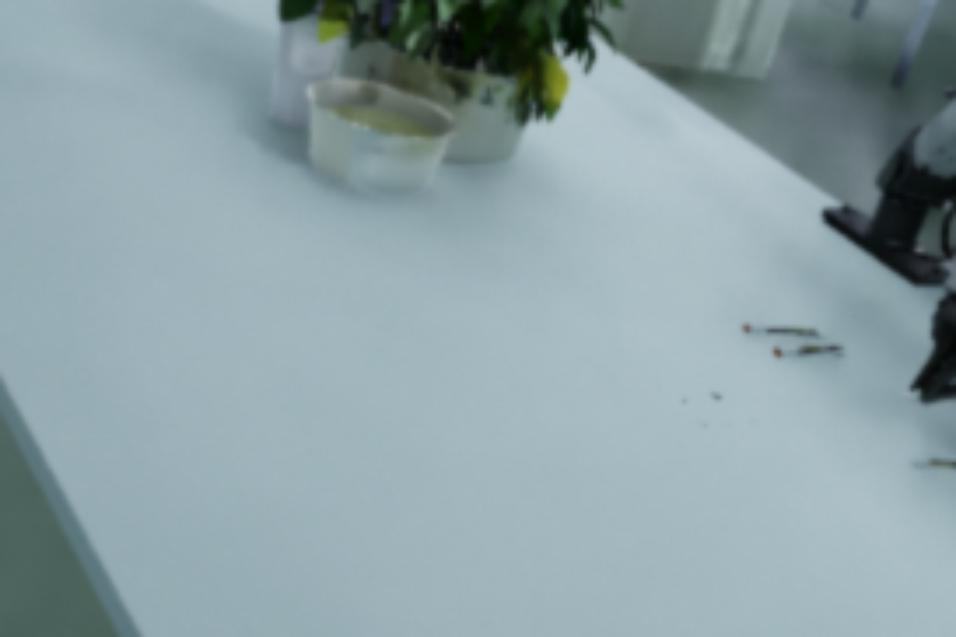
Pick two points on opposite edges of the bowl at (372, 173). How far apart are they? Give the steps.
Real size ≈ 14.2 cm
Edges: (312, 116), (441, 159)
Size in the image = √((441 - 312)² + (159 - 116)²) = 136 px
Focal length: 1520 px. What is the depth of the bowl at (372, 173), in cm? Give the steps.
Distance from the camera = focal length · real size / size in the image = 1520 · 14.2 / 136 = 158.7 cm
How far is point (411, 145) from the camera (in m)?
1.595
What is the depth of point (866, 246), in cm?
193.1
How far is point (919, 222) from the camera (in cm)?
190.8
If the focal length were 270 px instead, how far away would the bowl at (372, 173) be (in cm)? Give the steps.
Distance from the camera = focal length · real size / size in the image = 270 · 14.2 / 136 = 28.2 cm
